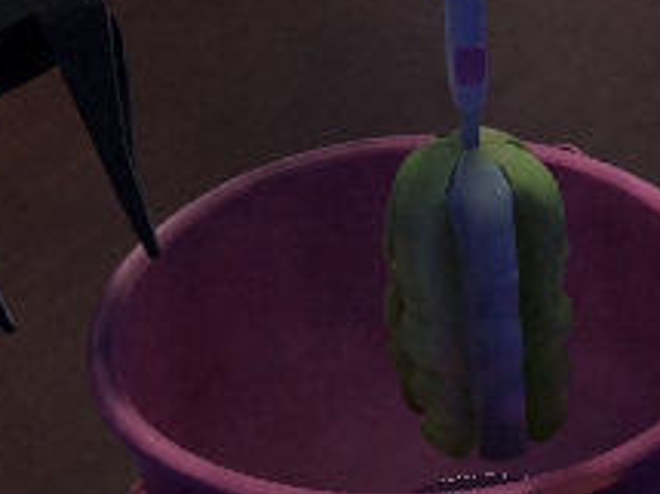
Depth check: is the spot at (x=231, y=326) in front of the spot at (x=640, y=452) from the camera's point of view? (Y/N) N
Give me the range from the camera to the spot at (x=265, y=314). 1073 millimetres
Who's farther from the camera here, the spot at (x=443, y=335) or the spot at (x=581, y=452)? the spot at (x=581, y=452)
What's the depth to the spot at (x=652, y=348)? 1048 millimetres
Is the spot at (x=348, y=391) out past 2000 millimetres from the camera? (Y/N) N
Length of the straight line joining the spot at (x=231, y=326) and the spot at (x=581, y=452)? 134 millimetres
